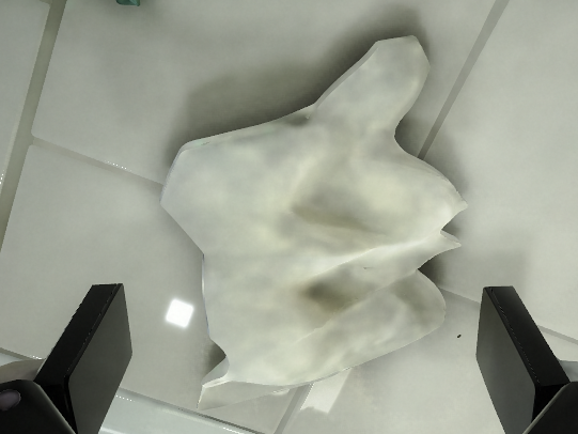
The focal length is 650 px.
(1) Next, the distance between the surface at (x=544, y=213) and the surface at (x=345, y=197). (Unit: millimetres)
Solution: 65
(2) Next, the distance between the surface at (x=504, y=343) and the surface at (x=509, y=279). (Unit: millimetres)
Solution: 81
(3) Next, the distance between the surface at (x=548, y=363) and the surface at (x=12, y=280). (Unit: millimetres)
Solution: 171
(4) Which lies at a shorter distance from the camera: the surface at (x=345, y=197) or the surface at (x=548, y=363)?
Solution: surface at (x=548, y=363)
